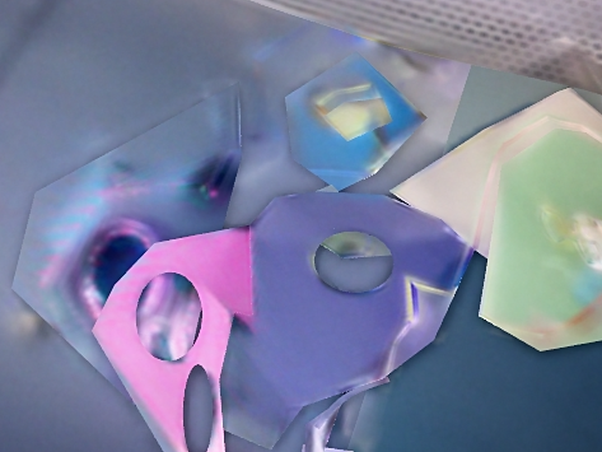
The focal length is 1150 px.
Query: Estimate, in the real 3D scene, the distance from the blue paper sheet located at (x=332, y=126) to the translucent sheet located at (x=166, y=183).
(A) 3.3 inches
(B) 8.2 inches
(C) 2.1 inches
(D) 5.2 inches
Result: D
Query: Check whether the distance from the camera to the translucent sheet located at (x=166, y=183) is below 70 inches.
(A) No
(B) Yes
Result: B
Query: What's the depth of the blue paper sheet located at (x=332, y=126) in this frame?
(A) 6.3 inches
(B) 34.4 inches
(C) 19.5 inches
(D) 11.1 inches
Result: B
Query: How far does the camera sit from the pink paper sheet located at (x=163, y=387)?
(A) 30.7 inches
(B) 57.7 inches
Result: A
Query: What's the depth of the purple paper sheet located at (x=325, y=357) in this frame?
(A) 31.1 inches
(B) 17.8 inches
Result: A
